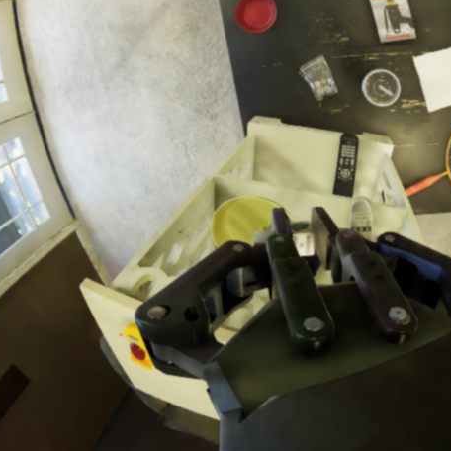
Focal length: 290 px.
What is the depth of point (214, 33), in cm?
116.8
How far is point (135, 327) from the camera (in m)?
0.242
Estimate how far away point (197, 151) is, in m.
1.451
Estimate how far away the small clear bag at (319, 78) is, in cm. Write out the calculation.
True size ≈ 7.4 cm
Endpoints: (308, 84), (331, 72)
Apparent size = sqrt((331 - 308)^2 + (84 - 72)^2) = 26 px
Depth = focal length * true size / apparent size = 290 * 7.4 / 26 = 82.5 cm
